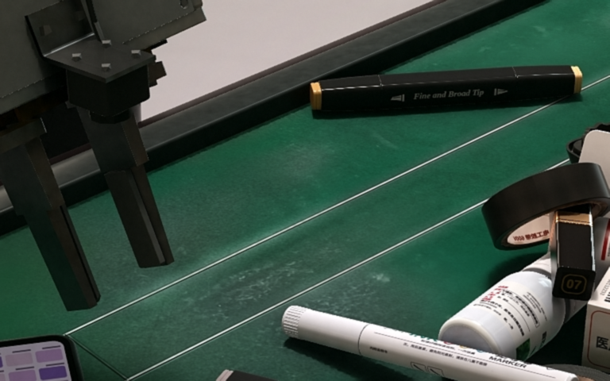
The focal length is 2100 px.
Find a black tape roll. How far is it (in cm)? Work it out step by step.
Location: (528, 221)
Opposite edges: (487, 229), (606, 182)
Size in the image = sqrt((606 - 487)^2 + (229 - 182)^2) = 128 px
Actual size ≈ 5.9 cm
Distance from the camera = focal length * actual size / size in the image = 2100 * 5.9 / 128 = 96.8 cm
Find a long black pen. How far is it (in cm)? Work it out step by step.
Location: (418, 87)
Opposite edges: (382, 92), (516, 83)
Size in the image = sqrt((516 - 382)^2 + (92 - 83)^2) = 134 px
Actual size ≈ 7.4 cm
Distance from the camera = focal length * actual size / size in the image = 2100 * 7.4 / 134 = 116.0 cm
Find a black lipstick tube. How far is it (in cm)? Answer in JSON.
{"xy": [569, 244], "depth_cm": 93.4}
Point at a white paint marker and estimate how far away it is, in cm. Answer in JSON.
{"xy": [376, 339], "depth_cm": 92.0}
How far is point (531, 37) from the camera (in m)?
1.208
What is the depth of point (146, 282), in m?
0.992
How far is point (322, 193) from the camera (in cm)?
106.2
